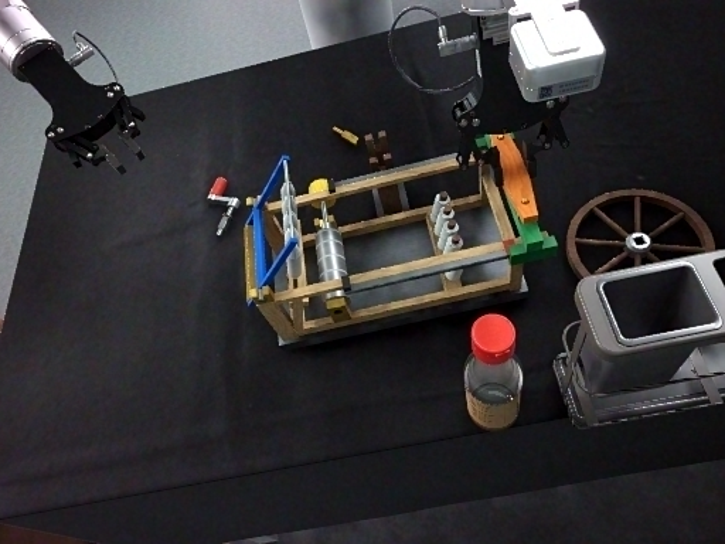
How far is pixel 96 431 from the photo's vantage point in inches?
23.55

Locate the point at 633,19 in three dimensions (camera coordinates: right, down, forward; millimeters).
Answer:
(357, -333, 754)

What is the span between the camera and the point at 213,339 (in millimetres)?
628

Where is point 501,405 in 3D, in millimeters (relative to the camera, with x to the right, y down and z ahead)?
(110, 106, 454)

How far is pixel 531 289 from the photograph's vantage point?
58.5 centimetres

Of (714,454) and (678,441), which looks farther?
(714,454)

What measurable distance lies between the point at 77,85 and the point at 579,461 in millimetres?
691

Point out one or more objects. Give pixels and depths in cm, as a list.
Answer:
- sauce bottle (500, 405): 45.3 cm
- green wooden beam (530, 238): 48.2 cm
- grey utensil holder (591, 299): 38.1 cm
- utensil cup (630, 301): 41.2 cm
- orange wooden bar (513, 180): 49.7 cm
- wheel (639, 245): 56.6 cm

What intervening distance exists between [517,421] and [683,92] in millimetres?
449

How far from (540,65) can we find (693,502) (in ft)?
3.665

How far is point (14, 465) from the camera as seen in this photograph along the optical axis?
596 mm

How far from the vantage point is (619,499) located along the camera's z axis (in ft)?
3.707

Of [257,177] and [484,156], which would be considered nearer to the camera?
[484,156]

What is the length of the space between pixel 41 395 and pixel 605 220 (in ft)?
2.093

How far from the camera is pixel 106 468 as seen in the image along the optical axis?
575mm

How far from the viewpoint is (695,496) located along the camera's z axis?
1107 mm

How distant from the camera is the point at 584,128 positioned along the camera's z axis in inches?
26.70

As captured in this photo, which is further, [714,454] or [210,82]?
[210,82]
